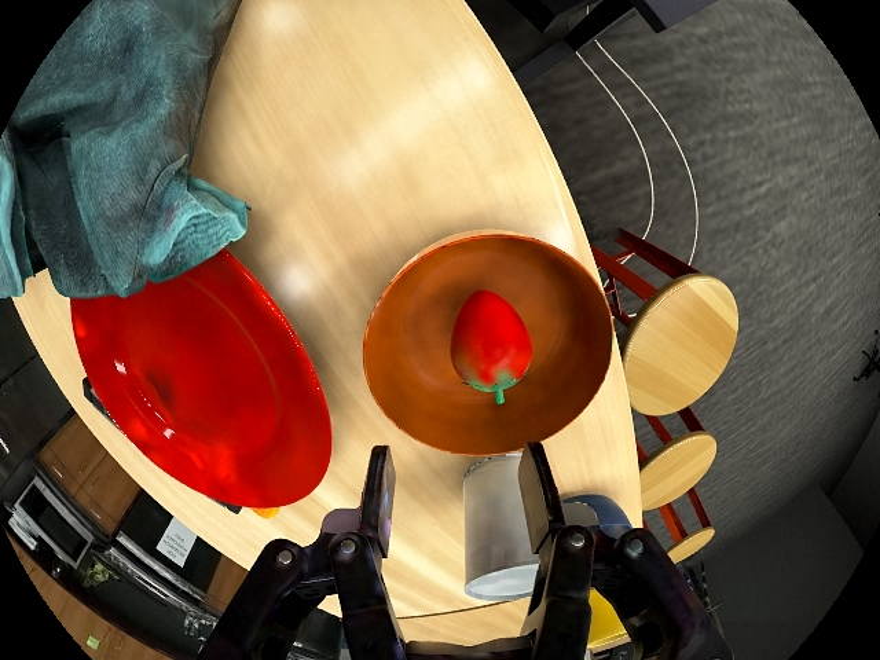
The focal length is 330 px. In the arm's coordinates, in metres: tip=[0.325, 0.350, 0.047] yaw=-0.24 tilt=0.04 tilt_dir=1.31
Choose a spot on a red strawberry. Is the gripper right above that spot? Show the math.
Red strawberry: pixel (488, 325)
Where the gripper would land: (451, 353)
Error right in the image ≈ 0.014 m
Error up in the image ≈ 0.035 m
Image right, in the arm's axes = (cos(yaw), sin(yaw)) = (cos(-0.24), sin(-0.24)) = (0.971, -0.238)
Image up, in the arm's axes = (-sin(yaw), cos(yaw)) = (0.238, 0.971)
Move = error right * image right + error up * image up = 0.014 * (0.971, -0.238) + 0.035 * (0.238, 0.971) = (0.022, 0.031) m
Goal = tip + move = (0.325, 0.350) + (0.022, 0.031) = (0.347, 0.381) m
Length of the move = sqrt(0.022^2 + 0.031^2) = 0.038 m
Lined up (within 0.02 m)? 0.038 >= 0.02, so no
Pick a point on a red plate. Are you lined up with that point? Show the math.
Red plate: pixel (173, 384)
Where the gripper would land: (451, 353)
Error right in the image ≈ -0.224 m
Error up in the image ≈ -0.034 m
Image right, in the arm's axes = (cos(yaw), sin(yaw)) = (cos(-0.24), sin(-0.24)) = (0.971, -0.238)
Image up, in the arm's axes = (-sin(yaw), cos(yaw)) = (0.238, 0.971)
Move = error right * image right + error up * image up = -0.224 * (0.971, -0.238) + (-0.034) * (0.238, 0.971) = (-0.226, 0.020) m
Goal = tip + move = (0.325, 0.350) + (-0.226, 0.020) = (0.099, 0.370) m
Length of the move = sqrt((-0.226)^2 + 0.020^2) = 0.227 m
Lined up (within 0.02 m)? 0.227 >= 0.02, so no
